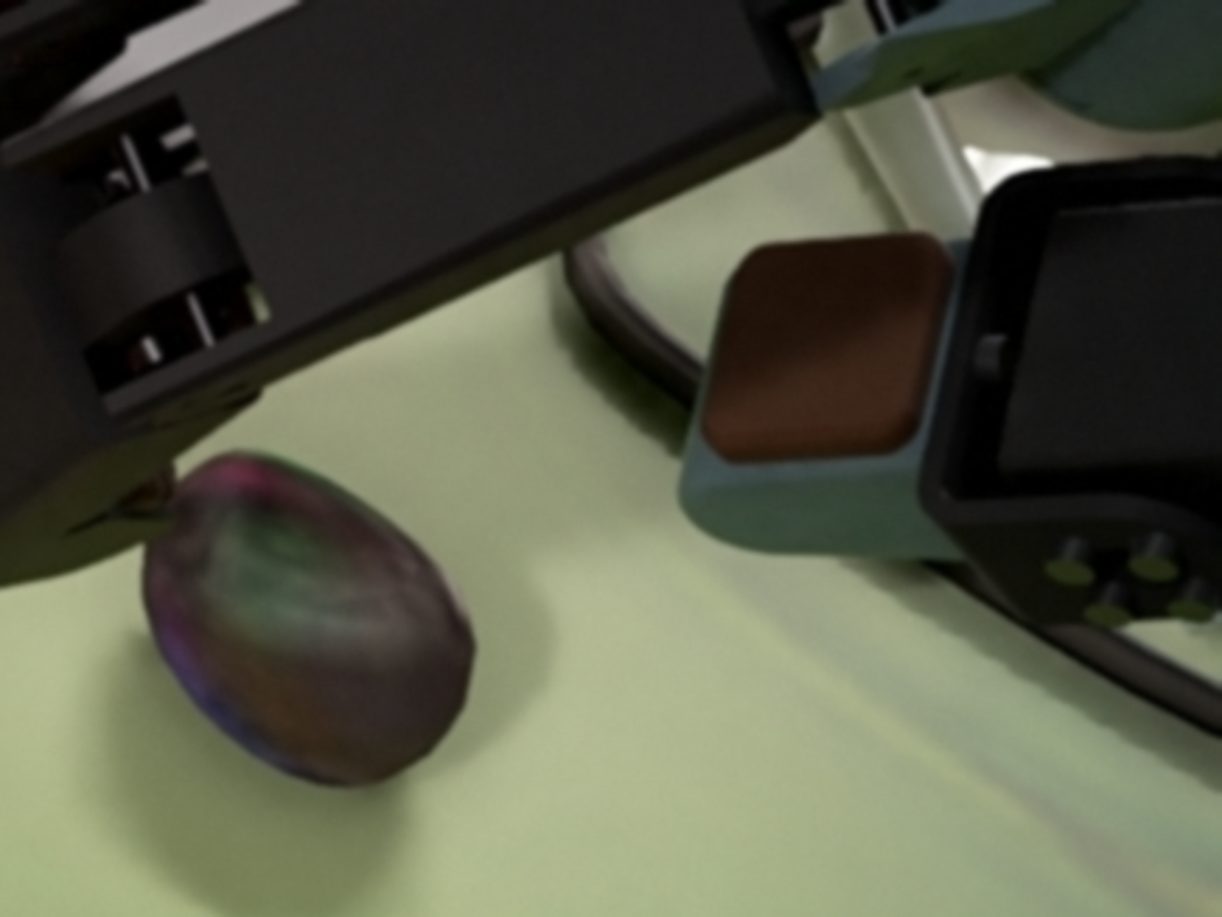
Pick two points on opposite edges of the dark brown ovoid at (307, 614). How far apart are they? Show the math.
Actual span ≈ 2.2 cm
Edge pixels: (225, 734), (379, 513)
Span in the image = √((379 - 225)² + (734 - 513)²) = 269 px
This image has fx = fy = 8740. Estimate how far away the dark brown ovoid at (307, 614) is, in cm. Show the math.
Distance from the camera = focal length × actual span / span in the image = 8740 × 2.2 / 269 = 71.5 cm
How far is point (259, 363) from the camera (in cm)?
59.0
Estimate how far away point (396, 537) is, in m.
0.69
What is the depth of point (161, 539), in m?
0.70
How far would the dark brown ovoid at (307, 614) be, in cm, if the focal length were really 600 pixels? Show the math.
Distance from the camera = focal length × actual span / span in the image = 600 × 2.2 / 269 = 4.9 cm
